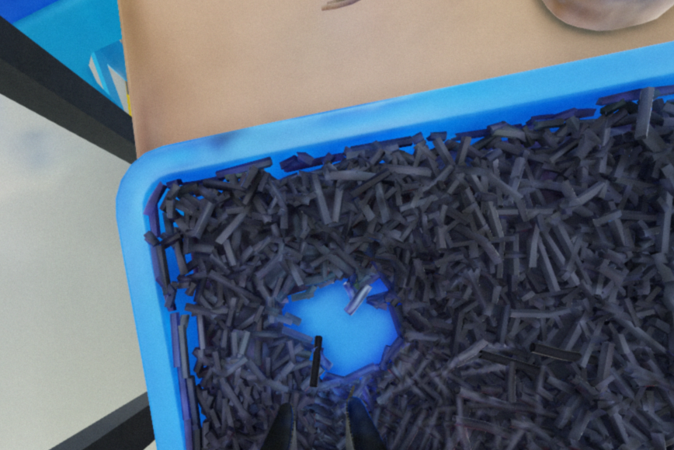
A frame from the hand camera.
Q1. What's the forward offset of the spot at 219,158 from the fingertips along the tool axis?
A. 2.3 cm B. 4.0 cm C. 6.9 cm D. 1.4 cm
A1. B

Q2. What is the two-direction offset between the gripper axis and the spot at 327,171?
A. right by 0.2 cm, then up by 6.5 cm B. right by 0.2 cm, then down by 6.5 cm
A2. A

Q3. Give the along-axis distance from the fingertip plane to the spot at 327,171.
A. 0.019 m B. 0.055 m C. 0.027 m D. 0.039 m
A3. D

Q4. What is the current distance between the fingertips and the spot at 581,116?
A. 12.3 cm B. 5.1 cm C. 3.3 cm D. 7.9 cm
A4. A

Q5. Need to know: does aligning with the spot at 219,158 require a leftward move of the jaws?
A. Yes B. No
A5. A

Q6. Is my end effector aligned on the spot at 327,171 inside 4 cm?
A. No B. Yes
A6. A

